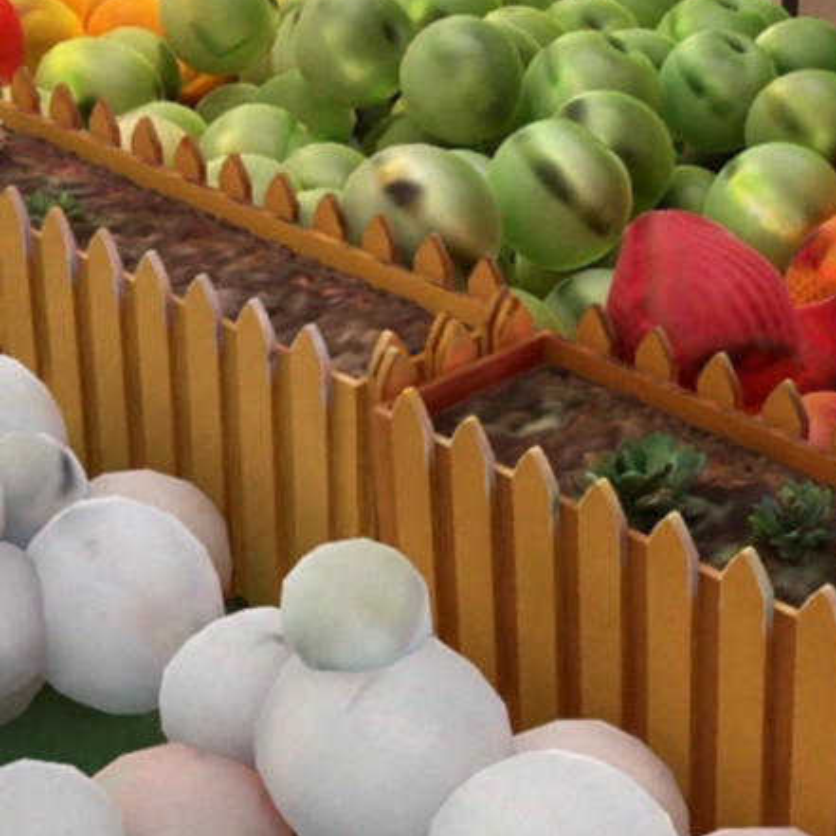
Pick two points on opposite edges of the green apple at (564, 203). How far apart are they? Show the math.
True size ≈ 7.7 cm
Opposite edges: (541, 121), (582, 265)
Size in pixels = √((582 − 541)² + (265 − 121)²) = 150 px
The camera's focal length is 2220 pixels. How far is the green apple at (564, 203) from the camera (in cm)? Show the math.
Distance from the camera = focal length × true size / size in pixels = 2220 × 7.7 / 150 = 114.0 cm
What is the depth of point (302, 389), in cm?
96.8
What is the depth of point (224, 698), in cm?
82.0
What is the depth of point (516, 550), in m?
0.89
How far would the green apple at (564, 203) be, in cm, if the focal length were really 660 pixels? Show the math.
Distance from the camera = focal length × true size / size in pixels = 660 × 7.7 / 150 = 33.9 cm
